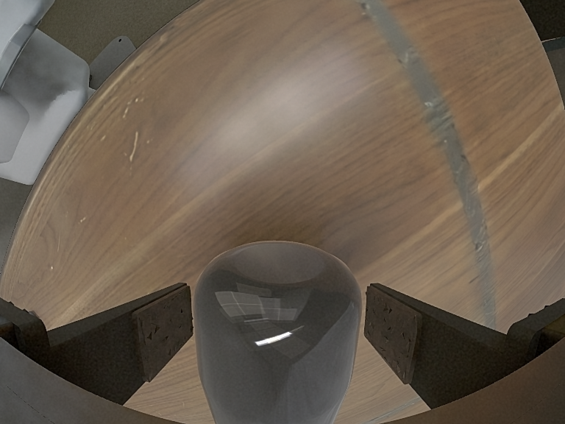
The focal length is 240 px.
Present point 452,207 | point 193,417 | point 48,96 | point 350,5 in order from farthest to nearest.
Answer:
point 48,96 > point 193,417 > point 452,207 > point 350,5

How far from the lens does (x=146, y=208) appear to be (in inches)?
6.04

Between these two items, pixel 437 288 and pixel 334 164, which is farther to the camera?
pixel 437 288

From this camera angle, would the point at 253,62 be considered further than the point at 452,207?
No

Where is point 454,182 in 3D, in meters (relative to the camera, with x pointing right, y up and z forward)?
(0.128, 0.022, 0.149)

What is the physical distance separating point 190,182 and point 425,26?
0.20 m

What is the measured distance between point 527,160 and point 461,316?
0.17 m

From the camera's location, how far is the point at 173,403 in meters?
0.22

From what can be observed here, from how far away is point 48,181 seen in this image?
146mm

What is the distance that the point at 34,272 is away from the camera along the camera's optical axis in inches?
6.78

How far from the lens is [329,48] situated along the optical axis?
127 millimetres

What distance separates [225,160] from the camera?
14.6 cm

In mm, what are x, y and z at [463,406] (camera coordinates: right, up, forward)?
(15, -16, 11)

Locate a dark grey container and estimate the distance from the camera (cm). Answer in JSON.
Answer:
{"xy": [296, 305], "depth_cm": 8.3}

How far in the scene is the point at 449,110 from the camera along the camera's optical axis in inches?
5.34

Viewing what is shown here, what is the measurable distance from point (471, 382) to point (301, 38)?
6.88 inches

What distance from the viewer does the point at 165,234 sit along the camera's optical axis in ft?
0.52

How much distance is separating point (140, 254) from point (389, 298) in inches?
6.69
